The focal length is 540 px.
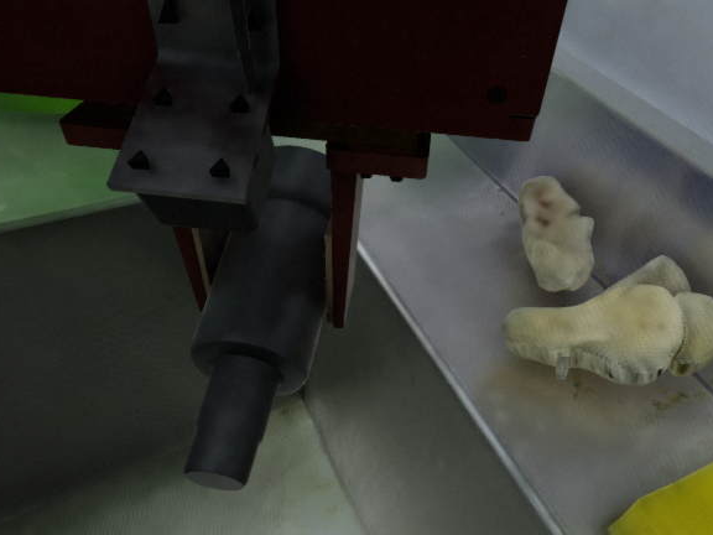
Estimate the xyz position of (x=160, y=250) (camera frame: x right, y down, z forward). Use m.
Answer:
(-0.107, -0.009, 0.302)

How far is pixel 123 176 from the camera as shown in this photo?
0.107 metres

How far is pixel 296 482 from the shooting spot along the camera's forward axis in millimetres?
427

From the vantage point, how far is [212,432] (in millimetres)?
148

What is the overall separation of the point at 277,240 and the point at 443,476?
0.142 meters

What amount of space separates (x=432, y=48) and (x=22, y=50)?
0.093 m

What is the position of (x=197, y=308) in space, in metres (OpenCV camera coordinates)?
(-0.099, 0.026, 0.345)

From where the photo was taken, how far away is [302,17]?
4.45 inches

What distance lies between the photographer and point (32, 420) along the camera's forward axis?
1.131 ft

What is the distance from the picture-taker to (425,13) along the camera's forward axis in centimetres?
10.9

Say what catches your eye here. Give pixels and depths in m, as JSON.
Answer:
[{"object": "cream food scrap", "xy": [562, 237], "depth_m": 0.231}]

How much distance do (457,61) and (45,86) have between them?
0.097 meters

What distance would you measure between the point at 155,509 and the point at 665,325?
37.7 cm

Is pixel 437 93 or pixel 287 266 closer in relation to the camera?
pixel 437 93

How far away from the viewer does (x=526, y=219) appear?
249mm

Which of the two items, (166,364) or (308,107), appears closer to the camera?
(308,107)

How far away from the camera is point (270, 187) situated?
0.185 m
